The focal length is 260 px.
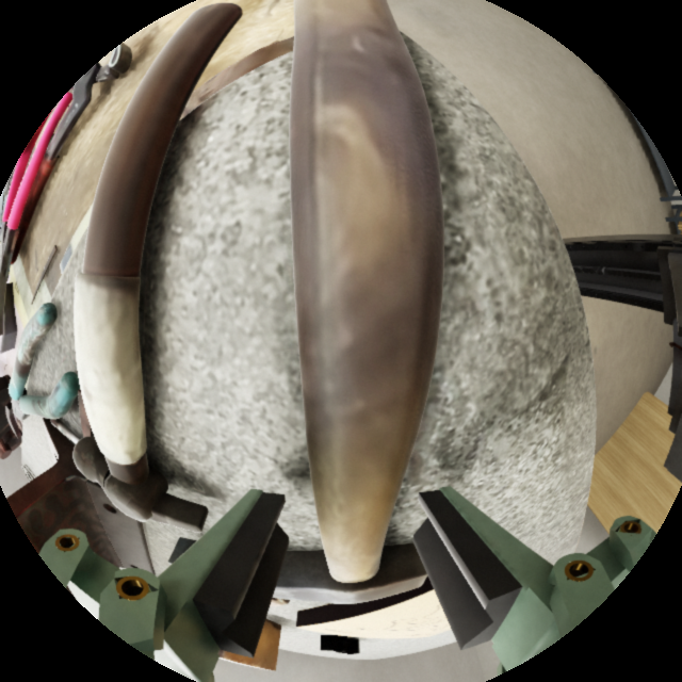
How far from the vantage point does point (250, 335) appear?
0.234ft

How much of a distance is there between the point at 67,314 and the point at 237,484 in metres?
0.111

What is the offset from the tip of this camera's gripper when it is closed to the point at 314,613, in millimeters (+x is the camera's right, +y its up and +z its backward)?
(-25, -158, -48)

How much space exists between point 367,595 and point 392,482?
0.264ft

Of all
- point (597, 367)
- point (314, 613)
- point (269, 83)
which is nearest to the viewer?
point (269, 83)

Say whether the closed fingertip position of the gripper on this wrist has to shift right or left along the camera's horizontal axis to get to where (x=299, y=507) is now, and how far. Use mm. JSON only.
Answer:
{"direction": "left", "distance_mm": 21}

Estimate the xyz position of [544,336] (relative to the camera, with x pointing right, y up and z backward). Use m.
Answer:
(0.073, 0.002, -0.072)

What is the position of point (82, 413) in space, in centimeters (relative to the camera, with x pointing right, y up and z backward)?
(-12.9, -3.6, -7.6)

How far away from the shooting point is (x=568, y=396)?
78 millimetres

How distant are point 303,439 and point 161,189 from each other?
9.8 cm

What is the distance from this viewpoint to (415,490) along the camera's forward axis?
0.087 metres

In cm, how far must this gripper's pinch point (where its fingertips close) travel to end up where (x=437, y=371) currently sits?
5.7

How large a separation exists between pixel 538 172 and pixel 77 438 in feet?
5.428

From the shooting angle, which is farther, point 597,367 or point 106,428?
point 597,367

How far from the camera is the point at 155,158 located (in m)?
0.047

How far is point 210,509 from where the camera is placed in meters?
0.092

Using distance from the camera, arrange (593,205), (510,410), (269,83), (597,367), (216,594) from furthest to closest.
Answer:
(597,367) → (593,205) → (510,410) → (269,83) → (216,594)

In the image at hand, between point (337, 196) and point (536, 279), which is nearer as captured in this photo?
point (337, 196)

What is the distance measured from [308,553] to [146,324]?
0.124 m

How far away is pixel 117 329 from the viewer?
0.177 ft

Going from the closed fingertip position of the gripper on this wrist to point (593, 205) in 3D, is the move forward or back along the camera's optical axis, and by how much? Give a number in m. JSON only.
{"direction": "forward", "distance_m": 0.759}

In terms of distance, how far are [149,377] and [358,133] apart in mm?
99

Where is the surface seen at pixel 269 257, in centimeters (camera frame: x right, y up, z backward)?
(-2.0, 2.3, -6.6)

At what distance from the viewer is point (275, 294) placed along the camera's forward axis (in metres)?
0.069

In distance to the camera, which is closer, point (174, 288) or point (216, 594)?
point (216, 594)

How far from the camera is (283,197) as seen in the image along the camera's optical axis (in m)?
0.062

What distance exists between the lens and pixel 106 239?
0.046 meters
